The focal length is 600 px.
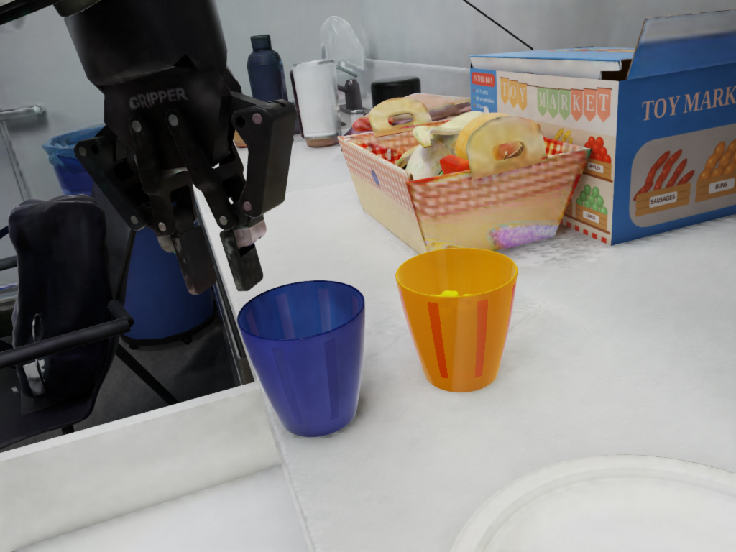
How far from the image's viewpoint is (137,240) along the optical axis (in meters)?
2.111

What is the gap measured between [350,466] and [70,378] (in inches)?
37.34

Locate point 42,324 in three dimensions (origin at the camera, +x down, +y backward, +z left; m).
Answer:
(0.087, -1.070, 0.586)

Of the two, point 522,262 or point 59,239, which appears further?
point 59,239

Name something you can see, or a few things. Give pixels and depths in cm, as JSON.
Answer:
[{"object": "dark blue bottle", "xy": [264, 81], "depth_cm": 121.1}, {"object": "checkered basket", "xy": [538, 185], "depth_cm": 58.7}, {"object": "white tumbler", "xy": [313, 90], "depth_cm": 115.0}, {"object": "blue plastic cup", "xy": [304, 377], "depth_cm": 34.1}, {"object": "orange plastic cup", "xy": [458, 361], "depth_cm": 38.1}]

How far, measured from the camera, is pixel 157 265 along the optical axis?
2174mm

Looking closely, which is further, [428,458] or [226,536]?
[226,536]

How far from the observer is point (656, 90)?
1.809ft

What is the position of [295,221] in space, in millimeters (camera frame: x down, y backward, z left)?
(-72, -785, 96)

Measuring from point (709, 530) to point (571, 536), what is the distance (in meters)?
0.060

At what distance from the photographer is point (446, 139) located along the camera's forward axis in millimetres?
693

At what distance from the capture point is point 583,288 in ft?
1.706

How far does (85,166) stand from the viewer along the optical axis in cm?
34.6

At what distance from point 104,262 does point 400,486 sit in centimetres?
96.2

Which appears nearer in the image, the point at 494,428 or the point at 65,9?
the point at 65,9

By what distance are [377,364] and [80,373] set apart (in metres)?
0.879

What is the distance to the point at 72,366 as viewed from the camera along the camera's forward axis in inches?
43.43

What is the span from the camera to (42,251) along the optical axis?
3.463 ft
